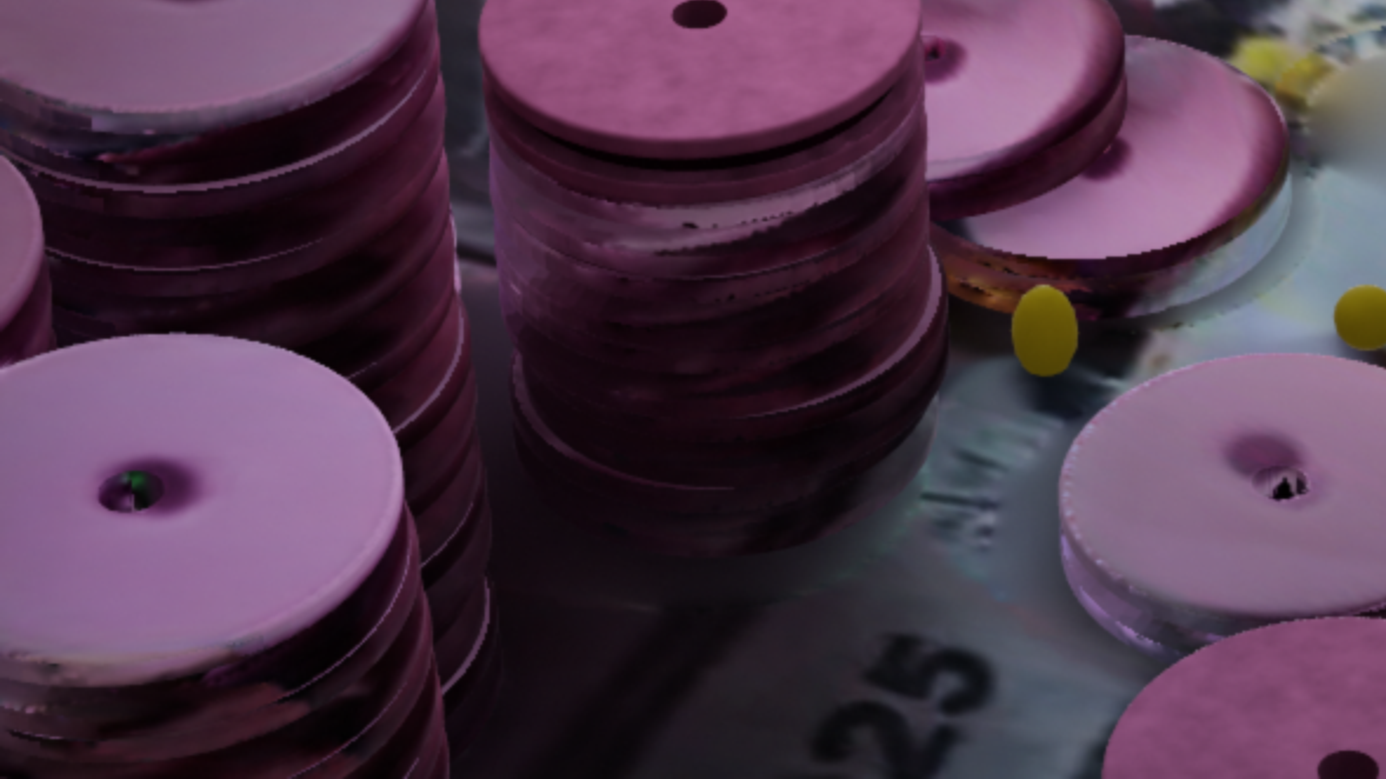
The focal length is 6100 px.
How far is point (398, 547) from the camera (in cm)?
99.1
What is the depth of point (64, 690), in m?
0.964
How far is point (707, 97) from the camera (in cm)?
118.2
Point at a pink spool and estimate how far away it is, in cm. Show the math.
Position in the image: (662, 60)
Edge pixels: (480, 51), (924, 51)
Apparent size = 924 - 480 = 444 px
True size ≈ 8.7 cm
Depth = focal length × true size / apparent size = 6100 × 8.7 / 444 = 119.5 cm
